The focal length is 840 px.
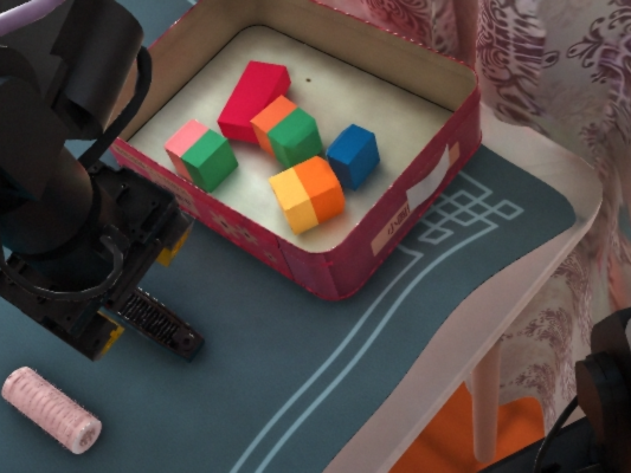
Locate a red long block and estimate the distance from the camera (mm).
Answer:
(237,116), 644 mm

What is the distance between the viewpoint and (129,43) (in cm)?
42.2

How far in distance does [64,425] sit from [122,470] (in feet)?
0.160

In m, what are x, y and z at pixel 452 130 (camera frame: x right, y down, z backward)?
(0.093, -0.072, -0.569)

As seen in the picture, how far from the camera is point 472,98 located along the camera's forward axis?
0.571m

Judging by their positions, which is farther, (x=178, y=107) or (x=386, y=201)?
(x=178, y=107)

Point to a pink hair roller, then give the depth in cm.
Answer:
(23, 394), 56.3 cm

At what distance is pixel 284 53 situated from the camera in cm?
70.6

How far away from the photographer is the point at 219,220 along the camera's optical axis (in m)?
0.593

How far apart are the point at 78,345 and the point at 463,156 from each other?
296mm

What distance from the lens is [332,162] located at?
60.0 centimetres

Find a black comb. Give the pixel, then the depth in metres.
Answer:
(181, 343), 0.574 metres

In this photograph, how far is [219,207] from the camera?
1.864 ft

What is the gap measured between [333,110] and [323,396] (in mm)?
234

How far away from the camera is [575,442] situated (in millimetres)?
506

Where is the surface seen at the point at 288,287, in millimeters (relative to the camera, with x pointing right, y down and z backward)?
(-19, 37, -596)

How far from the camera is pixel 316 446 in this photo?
0.535m

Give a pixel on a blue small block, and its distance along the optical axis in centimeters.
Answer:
(353, 150), 59.3 centimeters

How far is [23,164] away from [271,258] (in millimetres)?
260

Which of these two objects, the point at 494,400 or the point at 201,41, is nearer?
the point at 201,41

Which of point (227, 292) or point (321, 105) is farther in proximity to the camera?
point (321, 105)
